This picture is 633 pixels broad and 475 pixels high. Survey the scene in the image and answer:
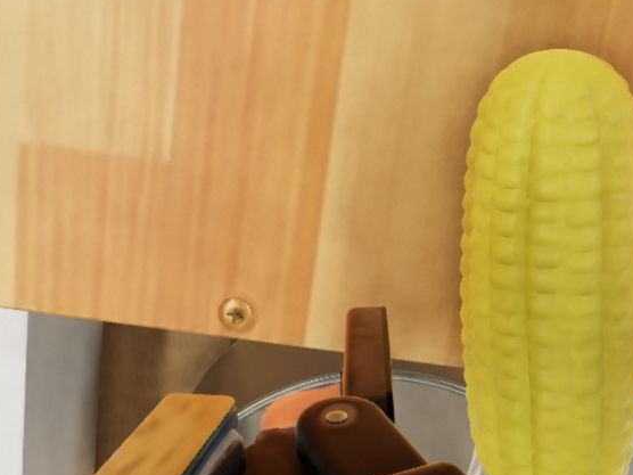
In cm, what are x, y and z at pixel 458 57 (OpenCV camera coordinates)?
(2.6, -3.4, 17.3)

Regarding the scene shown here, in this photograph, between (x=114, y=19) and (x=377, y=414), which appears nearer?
(x=377, y=414)

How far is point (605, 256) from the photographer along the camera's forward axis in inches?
6.12

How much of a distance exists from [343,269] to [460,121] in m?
0.038

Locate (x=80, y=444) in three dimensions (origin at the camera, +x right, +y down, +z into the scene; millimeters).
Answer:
(-71, 62, 283)

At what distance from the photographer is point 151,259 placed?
18.9 centimetres

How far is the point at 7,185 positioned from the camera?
0.186 metres

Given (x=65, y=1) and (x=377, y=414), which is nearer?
(x=377, y=414)

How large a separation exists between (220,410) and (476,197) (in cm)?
6.4

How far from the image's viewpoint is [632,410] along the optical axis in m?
0.169

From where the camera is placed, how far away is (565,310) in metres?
0.157

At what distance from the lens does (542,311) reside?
156mm

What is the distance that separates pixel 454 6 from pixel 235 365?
140 millimetres

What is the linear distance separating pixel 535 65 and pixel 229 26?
2.26 inches

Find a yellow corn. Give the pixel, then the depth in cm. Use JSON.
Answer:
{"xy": [578, 340], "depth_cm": 15.8}

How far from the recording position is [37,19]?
174 millimetres

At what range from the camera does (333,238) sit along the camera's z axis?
186 millimetres

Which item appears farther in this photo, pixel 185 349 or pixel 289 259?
pixel 185 349
